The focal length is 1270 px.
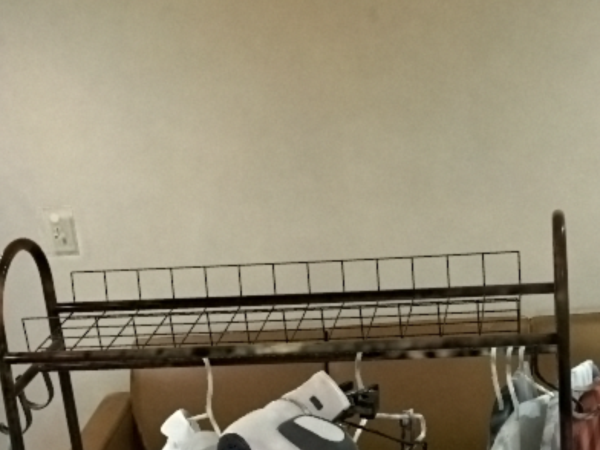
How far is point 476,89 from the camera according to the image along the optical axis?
3.60 meters

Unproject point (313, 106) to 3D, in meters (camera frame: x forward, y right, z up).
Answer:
(3.683, 0.038, 0.342)

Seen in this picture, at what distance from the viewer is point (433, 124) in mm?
3650

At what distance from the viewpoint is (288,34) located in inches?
143.03

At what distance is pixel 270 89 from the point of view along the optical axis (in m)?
3.69

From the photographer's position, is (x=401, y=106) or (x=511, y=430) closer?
(x=511, y=430)

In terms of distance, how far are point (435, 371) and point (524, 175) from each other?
622 mm

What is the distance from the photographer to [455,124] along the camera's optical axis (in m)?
3.64

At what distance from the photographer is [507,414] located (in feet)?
6.41

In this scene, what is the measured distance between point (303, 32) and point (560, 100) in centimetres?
75.4

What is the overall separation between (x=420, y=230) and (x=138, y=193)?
846mm

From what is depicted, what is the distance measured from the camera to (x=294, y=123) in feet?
12.15

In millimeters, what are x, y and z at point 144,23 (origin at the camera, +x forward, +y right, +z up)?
(3680, -443, 575)

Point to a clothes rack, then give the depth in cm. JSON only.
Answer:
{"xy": [54, 360], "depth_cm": 191.5}

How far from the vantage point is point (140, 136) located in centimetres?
377.9

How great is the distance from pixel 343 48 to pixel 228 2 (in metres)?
0.35

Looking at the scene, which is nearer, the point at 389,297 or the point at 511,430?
the point at 511,430
